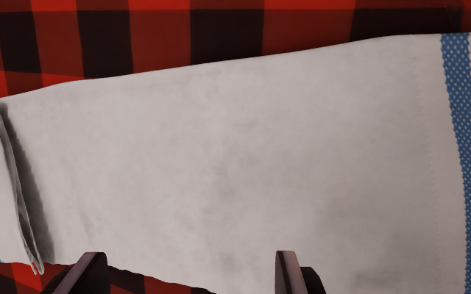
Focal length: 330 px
As shown by the wrist cam, the gripper reaches the spot at [291, 177] in aim by moving up.
Relative to my fingers, the spot at [291, 177] is on my right.
From the fingertips, the distance to the spot at [219, 134] comes to 7.1 centimetres.
Relative to the end effector, the spot at [365, 178] falls on the right.
